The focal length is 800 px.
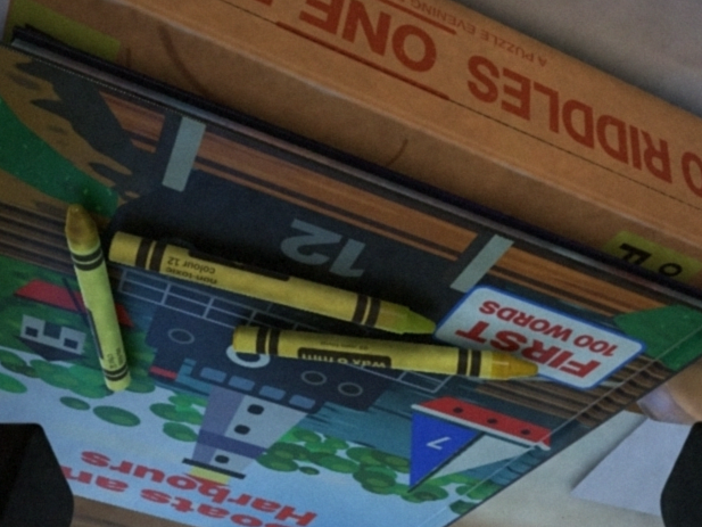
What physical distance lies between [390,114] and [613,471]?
30.6 centimetres

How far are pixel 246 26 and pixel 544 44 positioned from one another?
91 millimetres

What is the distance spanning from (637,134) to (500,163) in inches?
2.11

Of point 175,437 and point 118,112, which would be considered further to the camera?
point 175,437

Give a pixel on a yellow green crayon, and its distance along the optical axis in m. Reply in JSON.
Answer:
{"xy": [369, 313], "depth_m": 0.219}

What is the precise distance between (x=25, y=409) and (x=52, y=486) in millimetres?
218

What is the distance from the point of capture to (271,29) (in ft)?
0.599

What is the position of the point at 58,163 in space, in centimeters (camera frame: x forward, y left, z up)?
(19.7, 7.2, 2.5)

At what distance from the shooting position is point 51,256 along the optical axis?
22.8 centimetres

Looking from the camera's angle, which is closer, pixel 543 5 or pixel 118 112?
pixel 118 112

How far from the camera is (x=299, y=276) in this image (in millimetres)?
221

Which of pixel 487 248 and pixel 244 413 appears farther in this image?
pixel 244 413

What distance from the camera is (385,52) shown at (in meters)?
0.195

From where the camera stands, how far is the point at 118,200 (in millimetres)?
206

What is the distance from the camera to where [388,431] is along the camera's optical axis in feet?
0.936

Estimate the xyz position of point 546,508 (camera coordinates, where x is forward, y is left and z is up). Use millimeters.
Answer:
(474, -117, -146)

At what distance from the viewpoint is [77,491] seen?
367 mm

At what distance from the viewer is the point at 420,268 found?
0.693 ft
